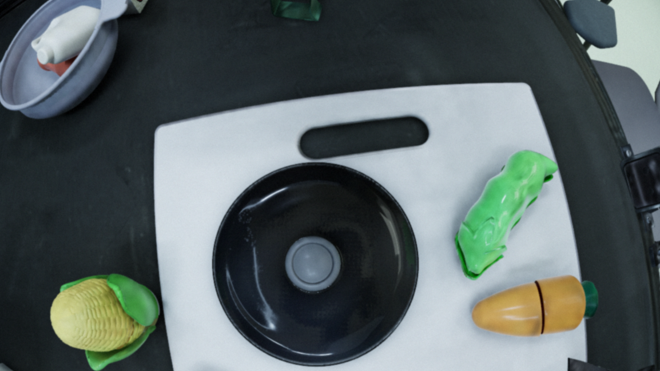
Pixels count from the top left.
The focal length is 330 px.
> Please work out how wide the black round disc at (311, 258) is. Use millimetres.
around 114 millimeters
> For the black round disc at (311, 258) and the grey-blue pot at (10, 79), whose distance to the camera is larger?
the grey-blue pot
